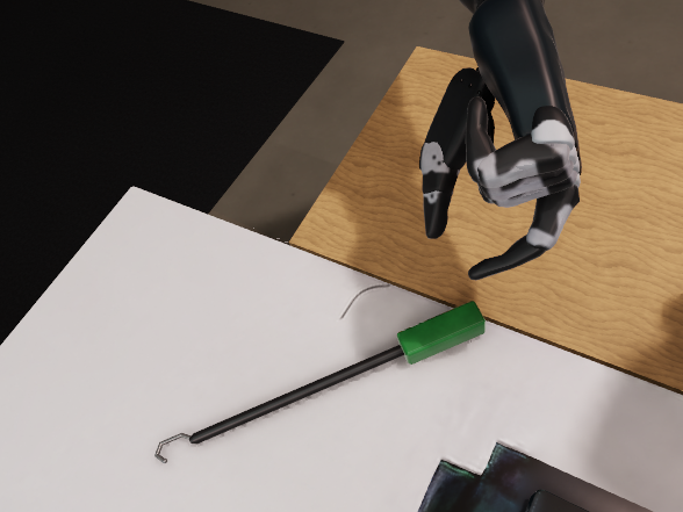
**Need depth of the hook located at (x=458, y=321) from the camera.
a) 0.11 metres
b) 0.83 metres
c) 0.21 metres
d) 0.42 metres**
d) 0.42 metres

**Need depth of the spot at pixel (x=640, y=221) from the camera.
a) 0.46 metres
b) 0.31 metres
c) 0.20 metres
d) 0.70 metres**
a) 0.46 metres

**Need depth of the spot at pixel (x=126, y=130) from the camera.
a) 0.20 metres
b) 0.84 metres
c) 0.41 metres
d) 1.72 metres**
d) 1.72 metres

